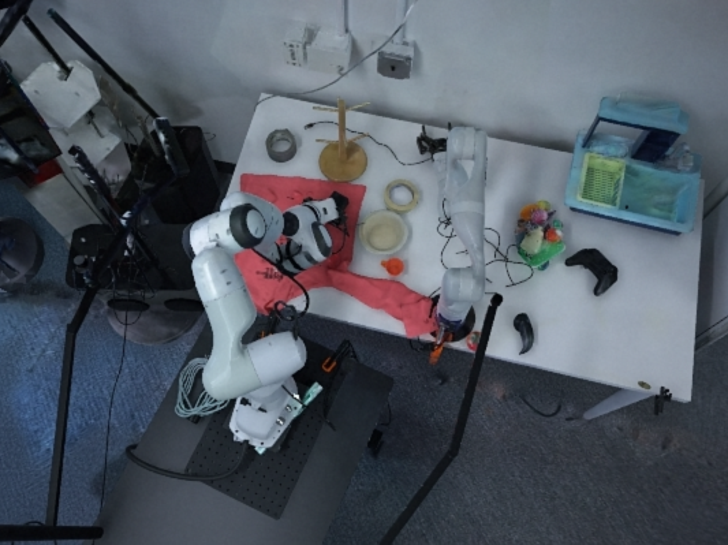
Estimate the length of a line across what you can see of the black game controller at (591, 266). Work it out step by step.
True size ≈ 14.5 cm
Opposite edges: (577, 252), (611, 286)
Size in pixels = √((611 − 577)² + (286 − 252)²) = 48 px
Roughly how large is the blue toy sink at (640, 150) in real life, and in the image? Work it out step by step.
True size ≈ 40.3 cm
Opposite edges: (626, 223), (651, 98)
Size in pixels = √((651 − 626)² + (223 − 98)²) = 127 px
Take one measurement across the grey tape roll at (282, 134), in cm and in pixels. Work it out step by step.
True size ≈ 11.4 cm
Opposite edges: (278, 129), (283, 162)
Size in pixels = √((283 − 278)² + (162 − 129)²) = 33 px
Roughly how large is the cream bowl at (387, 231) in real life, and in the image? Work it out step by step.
True size ≈ 16.2 cm
Opposite edges: (366, 249), (400, 215)
Size in pixels = √((400 − 366)² + (249 − 215)²) = 48 px
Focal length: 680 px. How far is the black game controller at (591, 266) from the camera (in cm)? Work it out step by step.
Distance = focal length × true size / size in pixels = 680 × 14.5 / 48 = 205.4 cm
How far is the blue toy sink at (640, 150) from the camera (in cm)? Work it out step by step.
Distance = focal length × true size / size in pixels = 680 × 40.3 / 127 = 215.8 cm
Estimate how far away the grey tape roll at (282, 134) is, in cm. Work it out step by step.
Distance = focal length × true size / size in pixels = 680 × 11.4 / 33 = 234.9 cm
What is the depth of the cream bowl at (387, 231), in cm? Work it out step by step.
Distance = focal length × true size / size in pixels = 680 × 16.2 / 48 = 229.5 cm
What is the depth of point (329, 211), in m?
2.008
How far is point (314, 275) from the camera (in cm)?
216.8
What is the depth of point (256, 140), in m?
2.366
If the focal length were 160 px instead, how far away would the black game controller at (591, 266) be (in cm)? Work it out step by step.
Distance = focal length × true size / size in pixels = 160 × 14.5 / 48 = 48.3 cm
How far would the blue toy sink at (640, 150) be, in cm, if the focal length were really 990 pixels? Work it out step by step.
Distance = focal length × true size / size in pixels = 990 × 40.3 / 127 = 314.1 cm
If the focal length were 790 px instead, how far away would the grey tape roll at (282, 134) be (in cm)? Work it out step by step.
Distance = focal length × true size / size in pixels = 790 × 11.4 / 33 = 272.9 cm
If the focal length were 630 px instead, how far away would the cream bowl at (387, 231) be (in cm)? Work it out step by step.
Distance = focal length × true size / size in pixels = 630 × 16.2 / 48 = 212.6 cm
